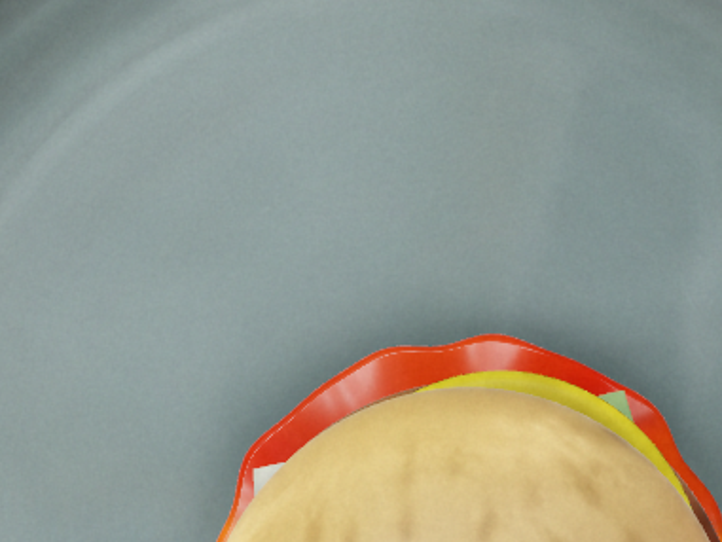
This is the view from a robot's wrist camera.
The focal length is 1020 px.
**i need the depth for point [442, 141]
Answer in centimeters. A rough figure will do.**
18 centimetres

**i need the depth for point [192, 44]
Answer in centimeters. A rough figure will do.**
19 centimetres

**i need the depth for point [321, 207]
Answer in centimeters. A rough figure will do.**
18 centimetres

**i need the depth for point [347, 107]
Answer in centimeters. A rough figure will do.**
18 centimetres

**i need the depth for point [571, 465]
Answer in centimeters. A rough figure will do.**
11 centimetres

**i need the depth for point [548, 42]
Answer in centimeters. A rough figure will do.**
18 centimetres

